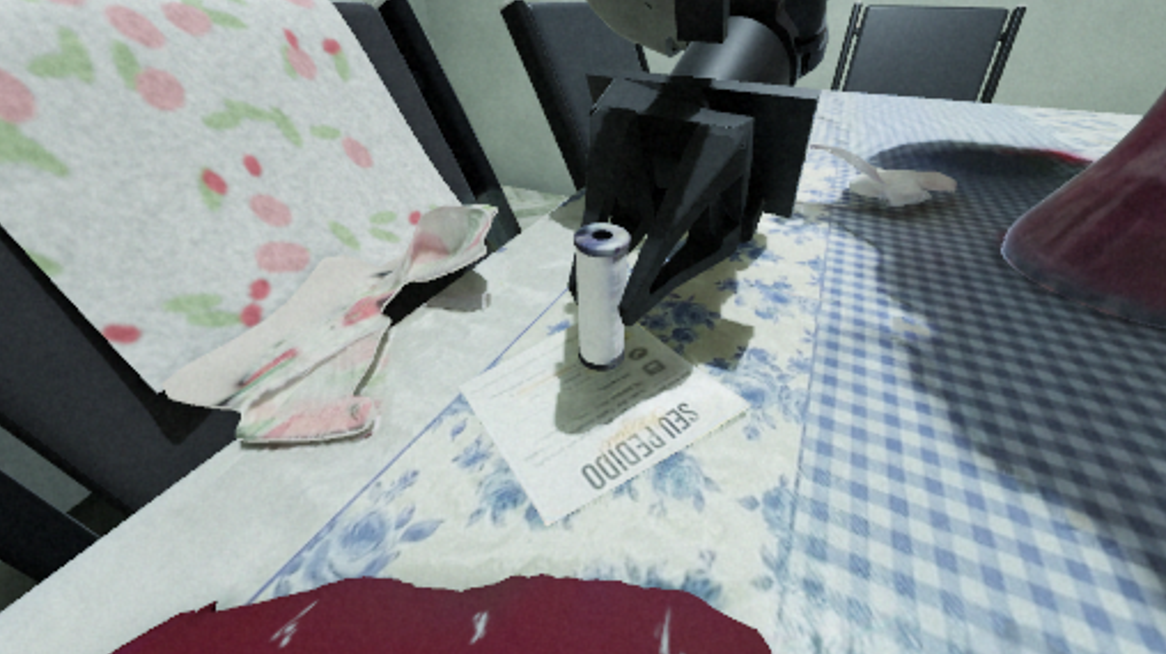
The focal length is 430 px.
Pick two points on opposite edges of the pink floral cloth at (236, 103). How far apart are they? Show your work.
Real size ≈ 22.8 cm
Opposite edges: (48, 276), (338, 11)
Size in pixels = sqrt((338 - 48)^2 + (276 - 11)^2) = 393 px
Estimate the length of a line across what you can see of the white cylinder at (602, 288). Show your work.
Real size ≈ 6.2 cm
Opposite edges: (602, 223), (602, 371)
Size in pixels = 371 - 223 = 148 px
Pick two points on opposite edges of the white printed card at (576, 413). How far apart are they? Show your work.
Real size ≈ 10.1 cm
Opposite edges: (502, 456), (679, 354)
Size in pixels = sqrt((679 - 502)^2 + (456 - 354)^2) = 204 px
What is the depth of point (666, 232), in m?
0.161
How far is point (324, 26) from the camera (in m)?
0.291
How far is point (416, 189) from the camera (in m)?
0.333
